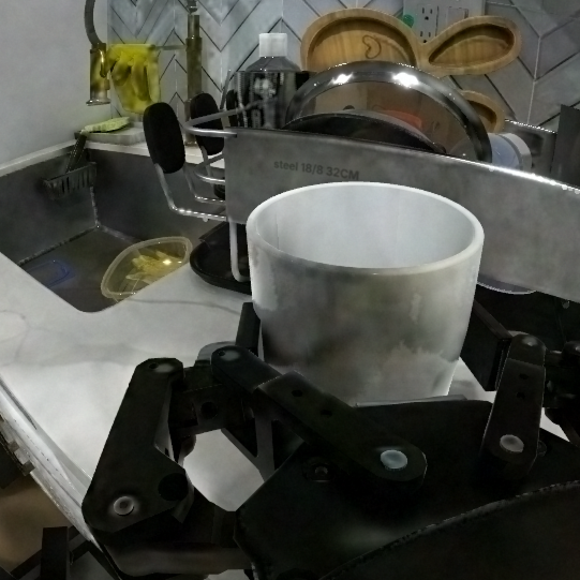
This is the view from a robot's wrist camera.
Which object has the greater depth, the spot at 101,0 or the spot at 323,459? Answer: The spot at 101,0
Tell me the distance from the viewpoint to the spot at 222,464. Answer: 18.8 cm
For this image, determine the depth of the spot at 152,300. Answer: 30.9 cm
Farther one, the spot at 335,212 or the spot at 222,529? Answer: The spot at 335,212
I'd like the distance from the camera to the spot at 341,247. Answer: 18.6 cm
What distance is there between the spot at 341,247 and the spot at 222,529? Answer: 13.9 cm
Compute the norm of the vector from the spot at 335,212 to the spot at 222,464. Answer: 13.0 cm
